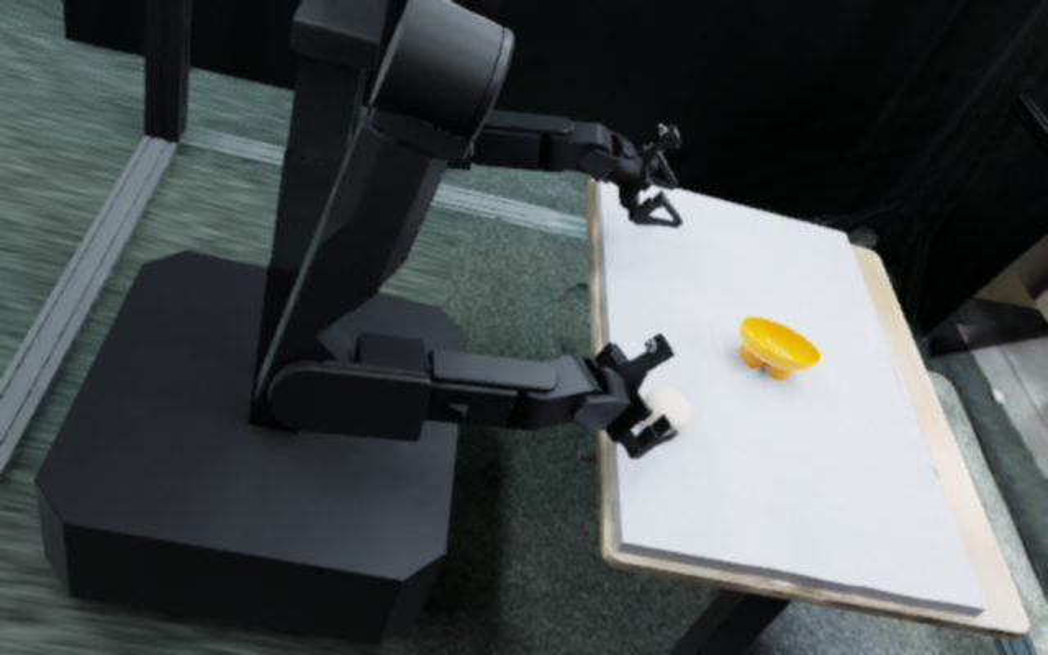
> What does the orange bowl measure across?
around 0.07 meters
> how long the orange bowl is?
around 0.12 meters
